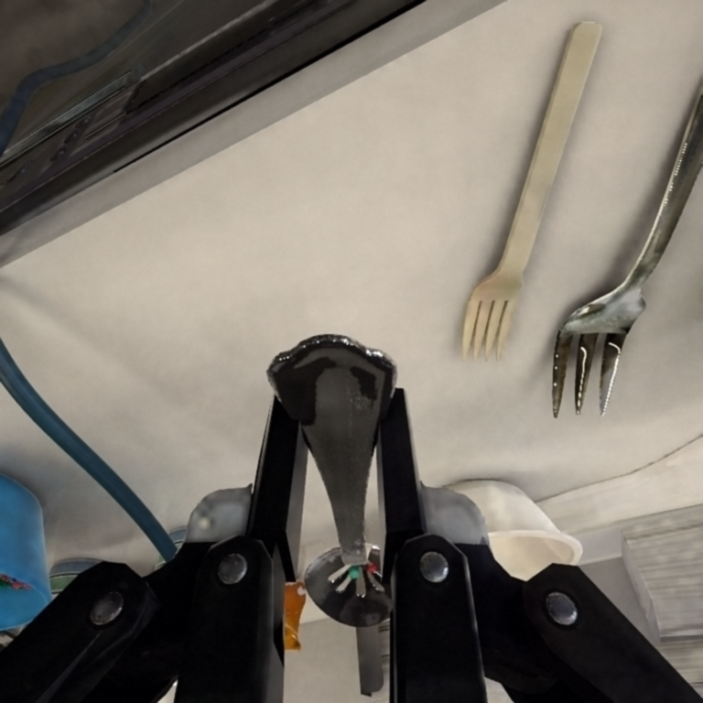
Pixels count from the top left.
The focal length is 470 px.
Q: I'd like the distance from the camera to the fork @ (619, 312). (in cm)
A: approx. 24.2cm
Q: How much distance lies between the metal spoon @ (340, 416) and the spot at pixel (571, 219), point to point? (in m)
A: approx. 0.160m
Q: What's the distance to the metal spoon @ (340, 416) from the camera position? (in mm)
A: approx. 101mm
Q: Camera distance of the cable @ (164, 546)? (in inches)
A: approx. 9.7in
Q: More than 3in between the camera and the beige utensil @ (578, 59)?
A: yes
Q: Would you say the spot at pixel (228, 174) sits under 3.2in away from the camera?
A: no
